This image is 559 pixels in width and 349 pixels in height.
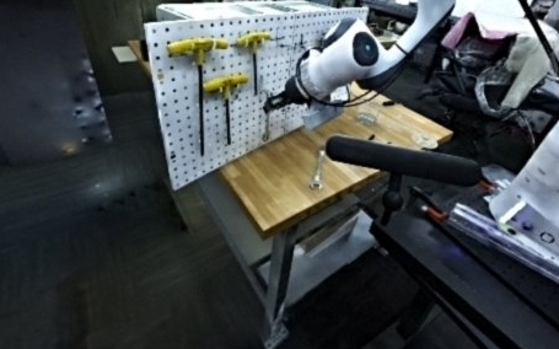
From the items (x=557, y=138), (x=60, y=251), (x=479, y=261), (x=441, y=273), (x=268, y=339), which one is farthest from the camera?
(x=60, y=251)

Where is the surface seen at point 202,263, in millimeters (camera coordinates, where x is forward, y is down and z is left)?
(1436, 387, 351)

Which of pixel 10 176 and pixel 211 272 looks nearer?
pixel 211 272

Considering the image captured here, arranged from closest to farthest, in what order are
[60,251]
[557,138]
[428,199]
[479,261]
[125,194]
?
[557,138] < [479,261] < [428,199] < [60,251] < [125,194]

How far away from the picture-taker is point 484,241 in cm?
65.5

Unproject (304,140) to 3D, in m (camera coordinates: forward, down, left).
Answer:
(0.952, -0.133, -0.093)

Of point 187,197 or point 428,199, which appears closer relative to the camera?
point 428,199

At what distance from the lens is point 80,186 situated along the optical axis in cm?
173.8

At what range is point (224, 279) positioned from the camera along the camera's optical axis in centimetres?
138.6

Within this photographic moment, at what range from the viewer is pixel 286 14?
2.212ft

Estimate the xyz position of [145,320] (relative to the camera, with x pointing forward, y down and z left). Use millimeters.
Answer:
(1254, 541, 513)

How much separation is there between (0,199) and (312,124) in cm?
186.7

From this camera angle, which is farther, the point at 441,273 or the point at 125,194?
the point at 125,194

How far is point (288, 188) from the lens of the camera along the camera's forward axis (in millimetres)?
777

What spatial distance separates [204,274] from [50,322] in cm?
55.8

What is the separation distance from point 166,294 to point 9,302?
0.583 meters

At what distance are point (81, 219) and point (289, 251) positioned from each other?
4.154 ft

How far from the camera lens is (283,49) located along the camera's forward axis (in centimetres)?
74.0

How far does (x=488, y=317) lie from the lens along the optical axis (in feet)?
0.894

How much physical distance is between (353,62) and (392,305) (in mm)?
1220

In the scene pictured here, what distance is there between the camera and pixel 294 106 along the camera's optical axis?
92.1 centimetres

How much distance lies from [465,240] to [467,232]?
0.028 meters

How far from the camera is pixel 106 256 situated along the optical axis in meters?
1.437
